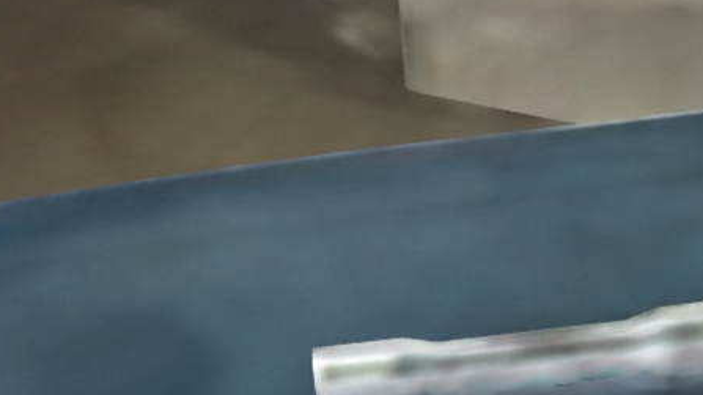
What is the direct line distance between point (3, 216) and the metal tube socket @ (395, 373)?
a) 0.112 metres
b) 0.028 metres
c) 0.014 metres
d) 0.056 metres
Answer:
a) 0.112 metres
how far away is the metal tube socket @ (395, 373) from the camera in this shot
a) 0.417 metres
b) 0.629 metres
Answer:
a) 0.417 metres
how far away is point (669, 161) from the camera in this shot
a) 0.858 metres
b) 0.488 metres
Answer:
b) 0.488 metres
